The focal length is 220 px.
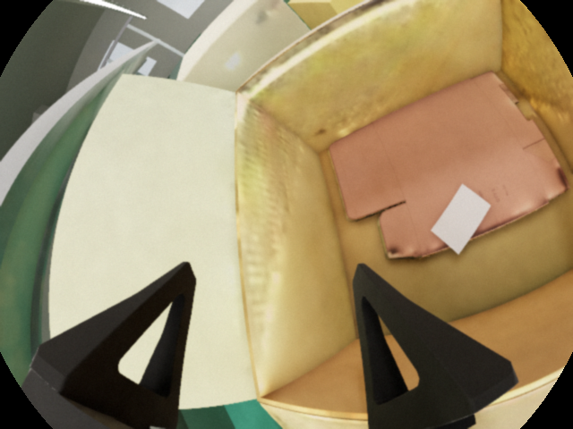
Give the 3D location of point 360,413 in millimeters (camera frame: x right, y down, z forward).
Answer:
(45, 122, 89)

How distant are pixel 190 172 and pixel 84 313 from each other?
0.508ft

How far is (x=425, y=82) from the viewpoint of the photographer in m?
0.263

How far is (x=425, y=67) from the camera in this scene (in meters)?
0.235

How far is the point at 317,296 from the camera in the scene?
0.252 meters

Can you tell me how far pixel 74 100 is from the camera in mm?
264

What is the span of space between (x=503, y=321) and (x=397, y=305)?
0.720 ft

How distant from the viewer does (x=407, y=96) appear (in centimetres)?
29.4

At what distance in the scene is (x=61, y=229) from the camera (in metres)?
0.108

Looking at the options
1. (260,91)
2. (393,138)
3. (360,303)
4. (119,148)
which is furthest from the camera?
(393,138)

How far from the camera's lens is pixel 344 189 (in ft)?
1.191

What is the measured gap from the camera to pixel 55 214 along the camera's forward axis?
1.309ft

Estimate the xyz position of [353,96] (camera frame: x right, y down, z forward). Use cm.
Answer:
(10.5, -18.5, 29.8)

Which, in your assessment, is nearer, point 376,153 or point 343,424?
point 343,424

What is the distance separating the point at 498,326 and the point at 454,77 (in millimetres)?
374

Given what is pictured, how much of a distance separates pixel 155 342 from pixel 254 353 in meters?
0.079

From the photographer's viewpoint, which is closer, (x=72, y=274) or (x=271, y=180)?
(x=72, y=274)

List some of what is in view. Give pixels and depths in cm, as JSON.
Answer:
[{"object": "flattened box", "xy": [438, 126], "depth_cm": 27.3}, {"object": "white paper slip", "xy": [452, 226], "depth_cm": 23.7}]
